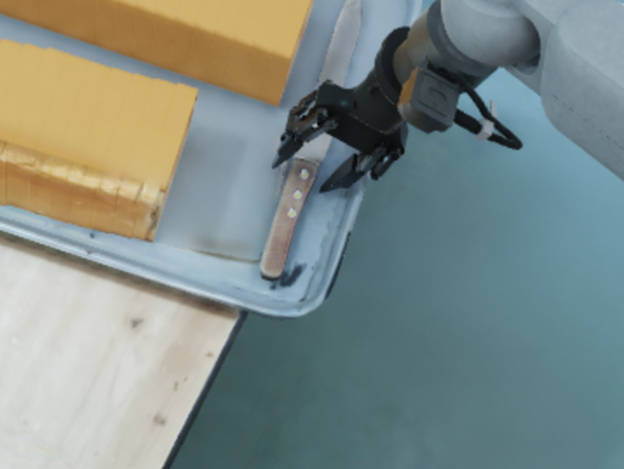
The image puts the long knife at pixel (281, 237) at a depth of 1.49 m.
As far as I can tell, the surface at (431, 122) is 1.30 m from the camera.
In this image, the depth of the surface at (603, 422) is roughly 2.44 m.
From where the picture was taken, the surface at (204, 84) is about 1.56 m away.
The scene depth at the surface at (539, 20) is 1.23 m.
